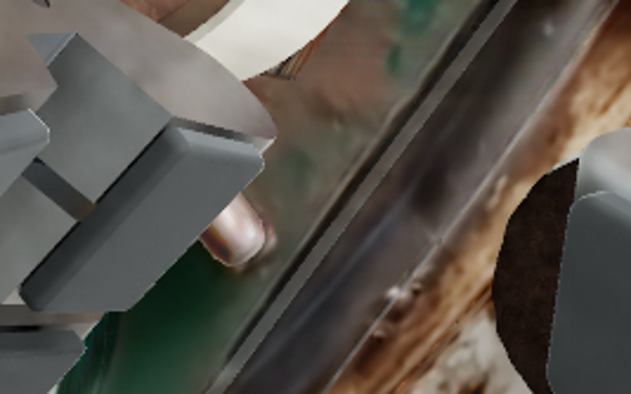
- How far is pixel column 232, row 86 from me, looking through this camera?
- About 13.1 centimeters.
- What's the range from the camera to pixel column 183, row 185?
- About 11.5 centimeters.
- Note to self: check how much farther pixel column 301, row 20 is from the camera than pixel column 20, row 331.
- About 10.4 centimeters.
- If you measured straight from pixel column 197, row 130 to pixel column 20, row 331 with a ruler, what would you get?
- About 2.9 centimeters.
- Tell me the distance from the viewpoint to pixel column 263, row 376.
- About 52.5 centimeters.
- Tell me the distance from the viewpoint to pixel column 197, row 130.
- About 11.5 centimeters.
- Distance of pixel column 199, row 173 from the lens?
- About 11.6 centimeters.
